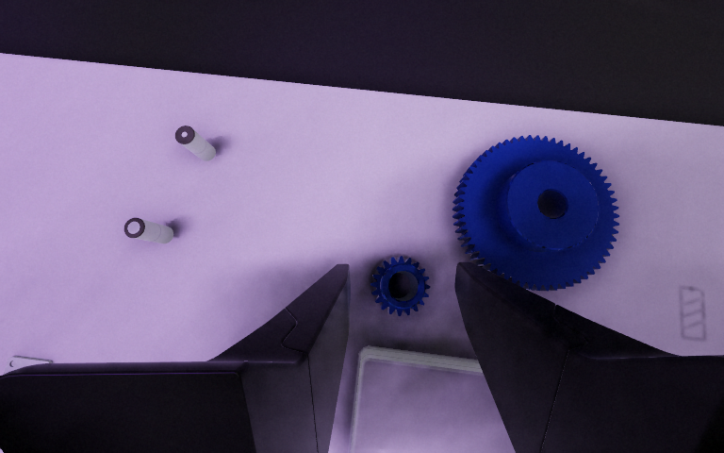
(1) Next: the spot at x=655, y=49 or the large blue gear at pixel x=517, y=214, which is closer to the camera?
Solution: the large blue gear at pixel x=517, y=214
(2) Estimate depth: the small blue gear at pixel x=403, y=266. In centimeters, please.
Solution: 11.5cm
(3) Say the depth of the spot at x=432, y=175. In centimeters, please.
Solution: 14.2cm
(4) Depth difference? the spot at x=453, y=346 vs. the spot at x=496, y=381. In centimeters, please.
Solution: 4.9cm
